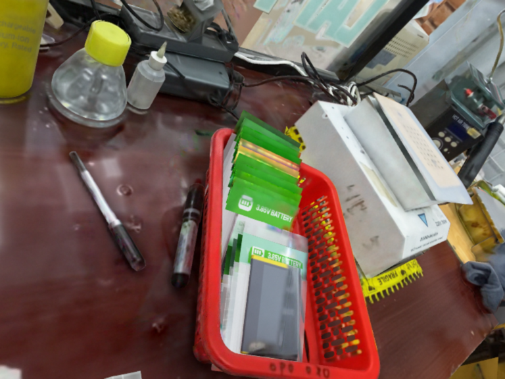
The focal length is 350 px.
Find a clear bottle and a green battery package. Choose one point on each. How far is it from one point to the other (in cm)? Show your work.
Clear bottle: pixel (98, 97), depth ≈ 38.1 cm
Green battery package: pixel (249, 178), depth ≈ 39.0 cm
Offset across the image ≈ 18.9 cm
Depth offset = 39.0 − 38.1 = 0.9 cm
Distance = √(offset across the image² + depth offset²) = √(18.9² + 0.9²) = 18.9 cm
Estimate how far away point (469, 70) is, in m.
0.807
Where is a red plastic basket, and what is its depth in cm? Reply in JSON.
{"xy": [217, 353], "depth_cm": 25.8}
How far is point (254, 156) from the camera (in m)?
0.407
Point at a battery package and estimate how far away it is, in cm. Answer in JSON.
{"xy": [259, 314], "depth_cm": 32.4}
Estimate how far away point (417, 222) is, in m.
0.502
